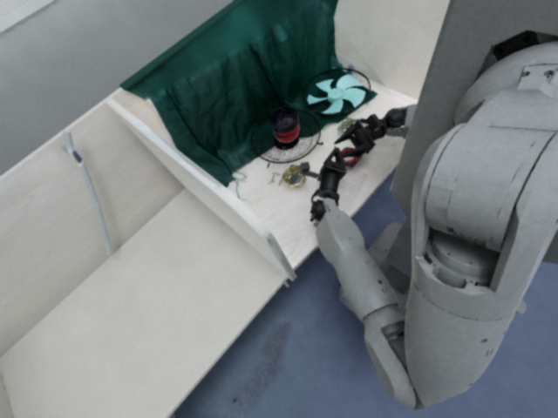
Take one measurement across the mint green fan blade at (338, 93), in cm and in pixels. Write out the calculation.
Actual size ≈ 22.0 cm
Opposite edges: (308, 103), (357, 88)
Size in pixels = √((357 - 308)² + (103 - 88)²) = 51 px
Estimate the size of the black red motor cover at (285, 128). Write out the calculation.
Actual size ≈ 14.6 cm
Opposite edges: (282, 107), (287, 142)
Size in pixels = √((287 - 282)² + (142 - 107)²) = 35 px
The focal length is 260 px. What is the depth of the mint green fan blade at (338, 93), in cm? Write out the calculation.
Distance = focal length · actual size / size in pixels = 260 · 22.0 / 51 = 112.2 cm
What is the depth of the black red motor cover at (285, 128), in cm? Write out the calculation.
Distance = focal length · actual size / size in pixels = 260 · 14.6 / 35 = 108.5 cm
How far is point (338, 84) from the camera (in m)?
1.170
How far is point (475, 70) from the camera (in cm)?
31.1
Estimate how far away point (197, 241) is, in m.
0.974
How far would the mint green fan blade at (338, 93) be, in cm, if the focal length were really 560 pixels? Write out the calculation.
Distance = focal length · actual size / size in pixels = 560 · 22.0 / 51 = 241.6 cm
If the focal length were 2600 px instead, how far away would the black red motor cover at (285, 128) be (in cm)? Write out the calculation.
Distance = focal length · actual size / size in pixels = 2600 · 14.6 / 35 = 1084.6 cm
